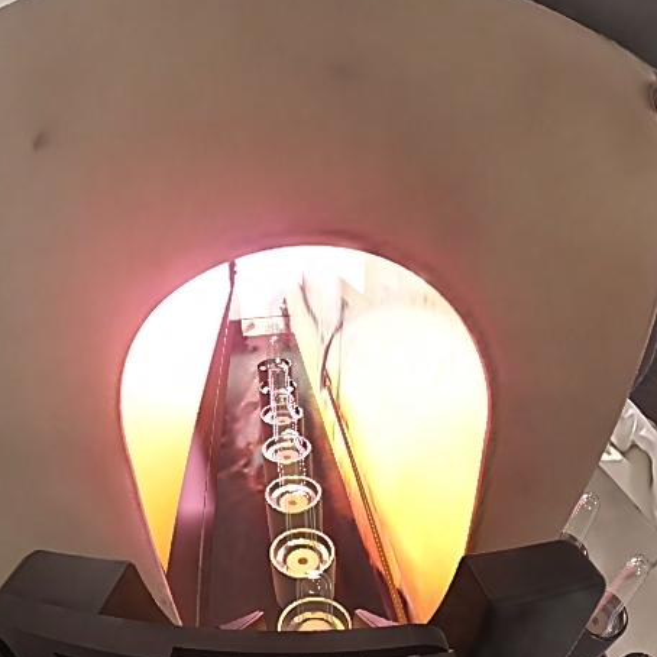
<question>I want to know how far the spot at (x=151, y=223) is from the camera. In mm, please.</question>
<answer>66 mm</answer>
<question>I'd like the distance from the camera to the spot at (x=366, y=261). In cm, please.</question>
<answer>25.5 cm</answer>
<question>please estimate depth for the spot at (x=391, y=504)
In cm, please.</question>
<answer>21.6 cm</answer>
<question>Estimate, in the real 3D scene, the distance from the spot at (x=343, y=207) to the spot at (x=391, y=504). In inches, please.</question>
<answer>7.7 in</answer>
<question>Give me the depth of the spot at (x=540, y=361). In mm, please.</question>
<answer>90 mm</answer>
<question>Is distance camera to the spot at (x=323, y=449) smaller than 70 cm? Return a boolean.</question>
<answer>True</answer>
